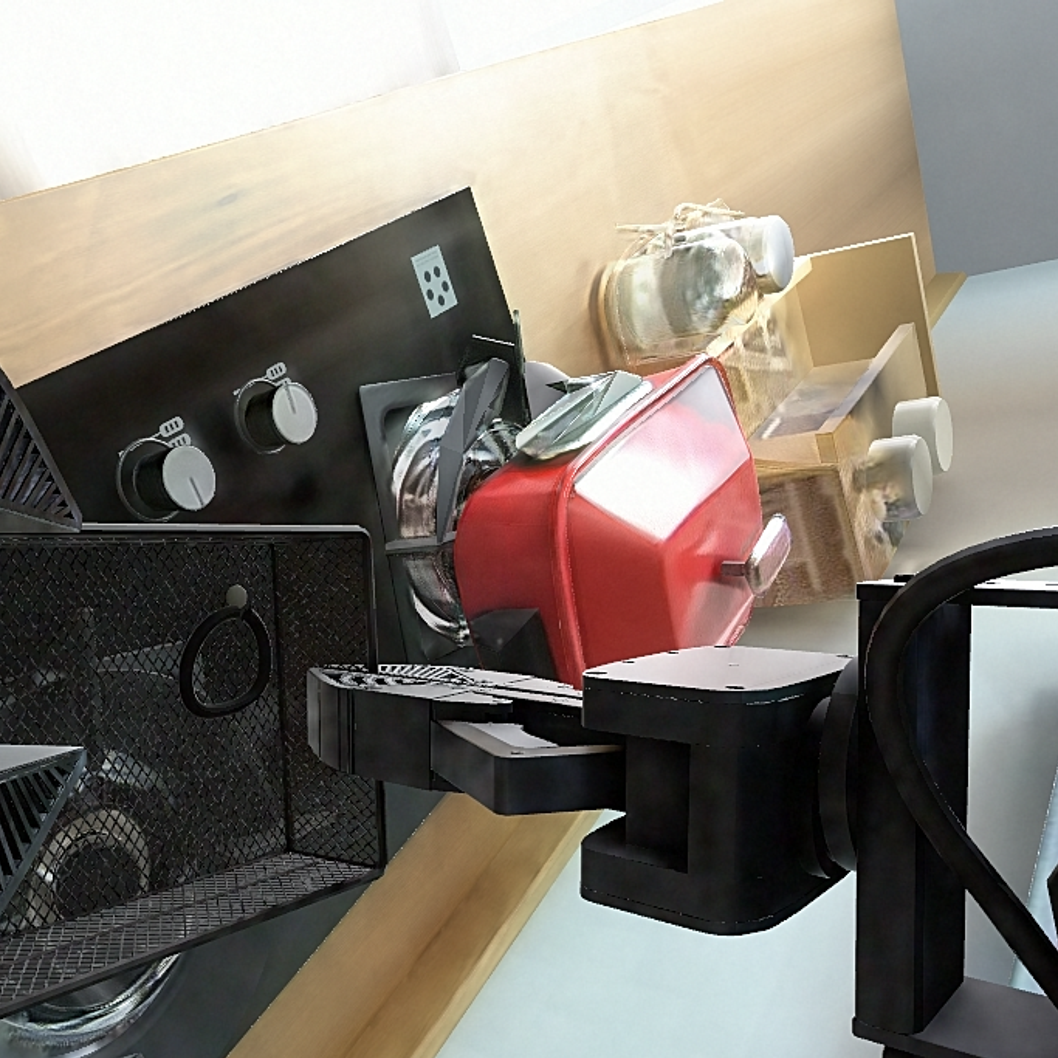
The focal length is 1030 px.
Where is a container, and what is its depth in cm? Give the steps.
Pixel: (663, 301)
Edges: (661, 251), (680, 339)
Span in the image = √((680 - 661)² + (339 - 251)²) = 90 px
Actual span ≈ 8.5 cm
Depth = focal length × actual span / span in the image = 1030 × 8.5 / 90 = 97.3 cm
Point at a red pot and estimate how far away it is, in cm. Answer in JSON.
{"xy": [494, 594], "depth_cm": 66.3}
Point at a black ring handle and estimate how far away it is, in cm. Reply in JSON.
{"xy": [202, 710], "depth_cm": 33.3}
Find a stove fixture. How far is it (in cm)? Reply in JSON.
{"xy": [498, 370], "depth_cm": 78.4}
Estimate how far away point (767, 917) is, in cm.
22.4
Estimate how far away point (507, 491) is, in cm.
66.1
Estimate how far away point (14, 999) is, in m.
0.242
